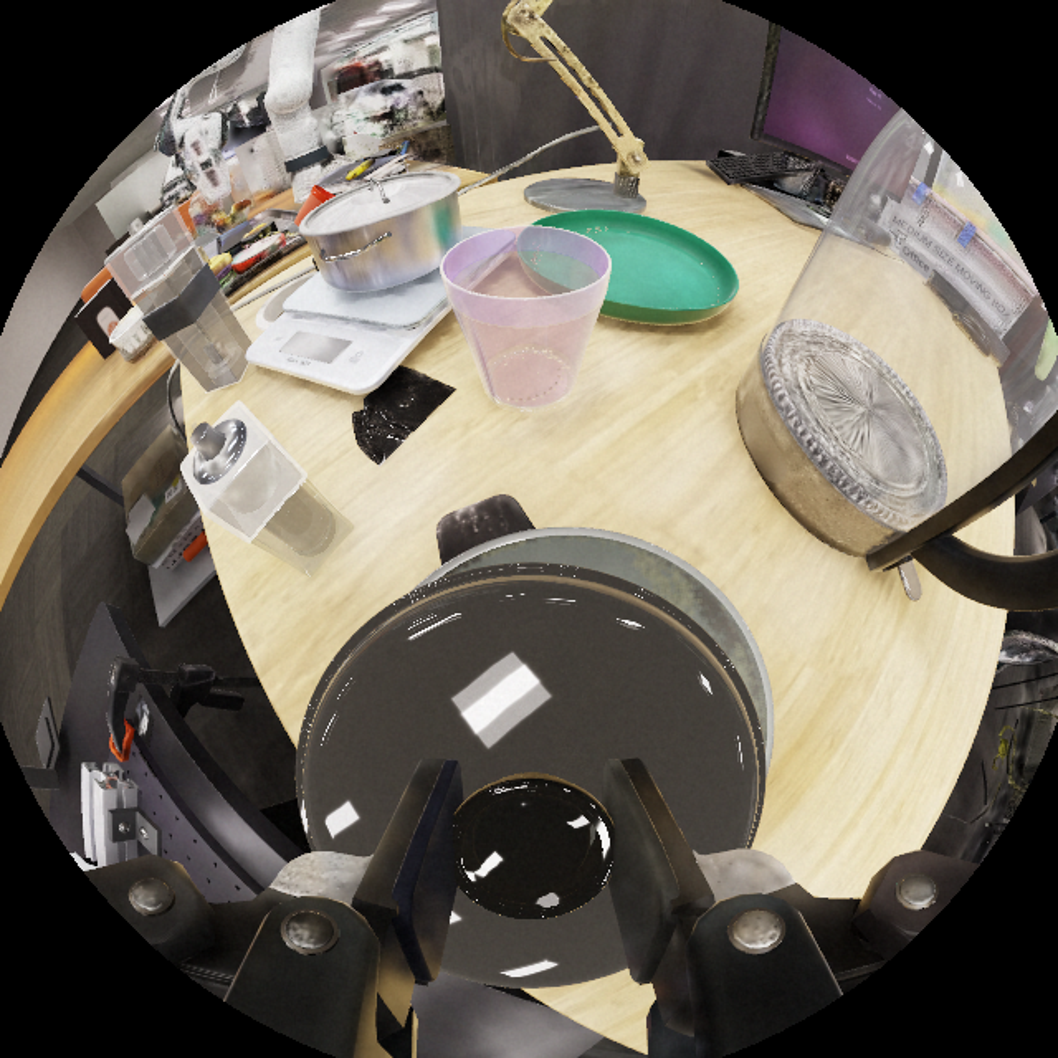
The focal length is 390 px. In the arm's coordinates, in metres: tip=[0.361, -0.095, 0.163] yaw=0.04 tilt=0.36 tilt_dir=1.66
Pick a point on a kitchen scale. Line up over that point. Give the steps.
Kitchen scale: pixel (352, 347)
Where the gripper would land: (533, 741)
Offset right in the picture ≈ -0.114 m
Offset up in the picture ≈ 0.213 m
Picture right, in the arm's axes = (cos(yaw), sin(yaw)) = (cos(0.04), sin(0.04)) = (0.999, 0.040)
Picture up, in the arm's axes = (-sin(yaw), cos(yaw)) = (-0.040, 0.999)
Move = offset right × picture right + offset up × picture up = -0.114 × (0.999, 0.040) + 0.213 × (-0.040, 0.999) = (-0.122, 0.208) m
Target = tip + move = (0.361, -0.095) + (-0.122, 0.208) = (0.239, 0.113) m
Distance to move = √((-0.122)² + 0.208²) = 0.241 m
Lined up before moving (within 0.02 m)? 0.241 ≥ 0.02, so no
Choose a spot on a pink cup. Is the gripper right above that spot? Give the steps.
Pink cup: pixel (548, 305)
Where the gripper would land: (533, 741)
Offset right in the picture ≈ 0.007 m
Offset up in the picture ≈ 0.151 m
Picture right, in the arm's axes = (cos(yaw), sin(yaw)) = (cos(0.04), sin(0.04)) = (0.999, 0.040)
Picture up, in the arm's axes = (-sin(yaw), cos(yaw)) = (-0.040, 0.999)
Move = offset right × picture right + offset up × picture up = 0.007 × (0.999, 0.040) + 0.151 × (-0.040, 0.999) = (0.001, 0.151) m
Target = tip + move = (0.361, -0.095) + (0.001, 0.151) = (0.362, 0.056) m
Distance to move = √(0.001² + 0.151²) = 0.151 m
Lined up (within 0.02 m)? 0.151 ≥ 0.02, so no
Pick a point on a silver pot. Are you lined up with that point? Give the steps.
Silver pot: pixel (376, 263)
Where the gripper would land: (533, 741)
Offset right in the picture ≈ -0.100 m
Offset up in the picture ≈ 0.258 m
Picture right, in the arm's axes = (cos(yaw), sin(yaw)) = (cos(0.04), sin(0.04)) = (0.999, 0.040)
Picture up, in the arm's axes = (-sin(yaw), cos(yaw)) = (-0.040, 0.999)
Move = offset right × picture right + offset up × picture up = -0.100 × (0.999, 0.040) + 0.258 × (-0.040, 0.999) = (-0.110, 0.254) m
Target = tip + move = (0.361, -0.095) + (-0.110, 0.254) = (0.251, 0.159) m
Distance to move = √((-0.110)² + 0.254²) = 0.277 m
Lined up (within 0.02 m)? 0.277 ≥ 0.02, so no
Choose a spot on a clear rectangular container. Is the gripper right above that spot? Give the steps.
Clear rectangular container: pixel (166, 288)
Where the gripper would land: (533, 741)
Offset right in the picture ≈ -0.234 m
Offset up in the picture ≈ 0.221 m
Picture right, in the arm's axes = (cos(yaw), sin(yaw)) = (cos(0.04), sin(0.04)) = (0.999, 0.040)
Picture up, in the arm's axes = (-sin(yaw), cos(yaw)) = (-0.040, 0.999)
Move = offset right × picture right + offset up × picture up = -0.234 × (0.999, 0.040) + 0.221 × (-0.040, 0.999) = (-0.243, 0.211) m
Target = tip + move = (0.361, -0.095) + (-0.243, 0.211) = (0.118, 0.116) m
Distance to move = √((-0.243)² + 0.211²) = 0.322 m
Lined up (within 0.02 m)? 0.322 ≥ 0.02, so no
